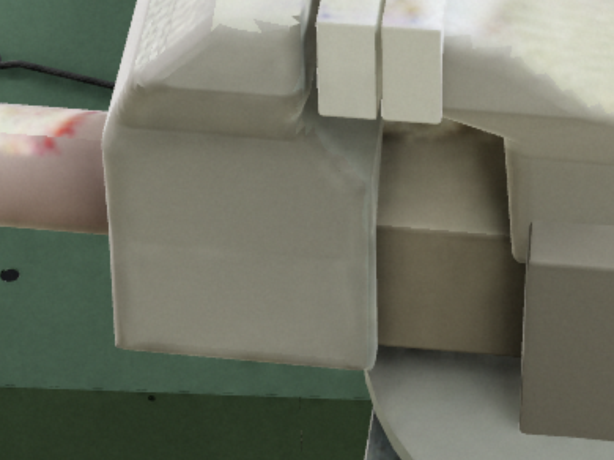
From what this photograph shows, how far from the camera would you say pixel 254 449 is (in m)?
1.765

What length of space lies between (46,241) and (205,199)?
1121 millimetres

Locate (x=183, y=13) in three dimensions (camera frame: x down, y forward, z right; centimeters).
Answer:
(-5.0, 68.0, -2.8)

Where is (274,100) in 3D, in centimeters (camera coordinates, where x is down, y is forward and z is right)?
(-3.0, 67.3, -0.7)

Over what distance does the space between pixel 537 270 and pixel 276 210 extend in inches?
2.57

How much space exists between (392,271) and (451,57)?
0.337 ft

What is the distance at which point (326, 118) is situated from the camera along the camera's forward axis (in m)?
0.708

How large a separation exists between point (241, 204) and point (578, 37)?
10.0 centimetres

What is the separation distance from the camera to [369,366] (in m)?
0.760

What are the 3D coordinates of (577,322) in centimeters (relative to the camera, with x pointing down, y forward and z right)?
(2.3, 72.6, 6.6)

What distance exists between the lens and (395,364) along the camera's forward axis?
0.777 m

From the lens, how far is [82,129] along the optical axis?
2.532 feet

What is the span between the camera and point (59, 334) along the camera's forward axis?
1775 millimetres

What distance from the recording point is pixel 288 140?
70.3 centimetres

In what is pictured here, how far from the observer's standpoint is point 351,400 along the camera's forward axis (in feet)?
5.677

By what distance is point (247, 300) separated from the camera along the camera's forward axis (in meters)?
0.747
